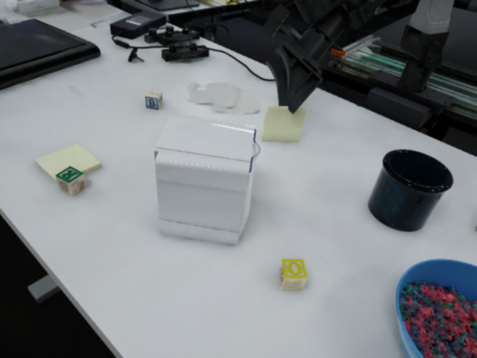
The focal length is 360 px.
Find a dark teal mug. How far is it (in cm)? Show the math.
Location: (403, 199)
Edge pixels: (396, 230), (424, 153)
Apparent size = sqrt((424 - 396)^2 + (230 - 153)^2) = 82 px
Real size ≈ 13.2 cm
Depth = focal length * real size / apparent size = 360 * 13.2 / 82 = 58.0 cm
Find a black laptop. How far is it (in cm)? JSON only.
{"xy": [51, 45], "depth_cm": 93.5}
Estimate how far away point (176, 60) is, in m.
1.00
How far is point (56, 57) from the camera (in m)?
0.89
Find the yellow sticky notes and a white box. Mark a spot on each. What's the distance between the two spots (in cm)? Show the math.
Yellow sticky notes: at (288, 124), depth ≈ 71.9 cm
White box: at (220, 189), depth ≈ 45.9 cm
Difference across the image ≈ 17.2 cm
Depth difference = 71.9 - 45.9 = 26.0 cm
Distance = sqrt(difference across the image^2 + depth difference^2) = sqrt(17.2^2 + 26.0^2) = 31.2 cm
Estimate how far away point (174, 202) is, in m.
0.48
